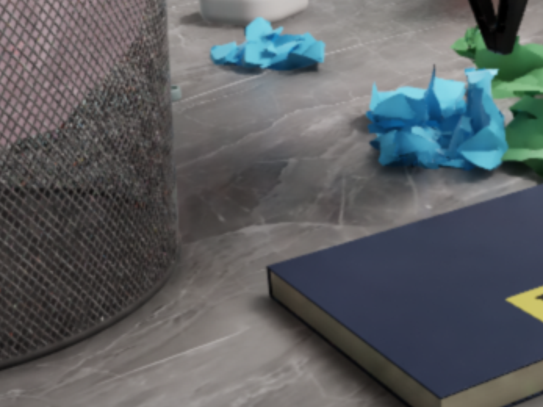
**Question:** Checking: how far is the point at (482, 263) from my camera right now? I need it in cm. Roughly is fine.
**Answer:** About 49 centimeters.

**Question:** How much farther than the blue paper scrap located at (424, 124) is the point at (376, 80) from the camera? I need it in cm. Roughly is fine.
**Answer:** About 12 centimeters.

**Question:** Could you estimate how far the point at (526, 85) is from the camera? I need it in cm. Roughly is fine.
**Answer:** About 75 centimeters.

**Question:** Please report the distance between the lens and the point at (61, 403). I need it in cm. Roughly is fine.
**Answer:** About 44 centimeters.

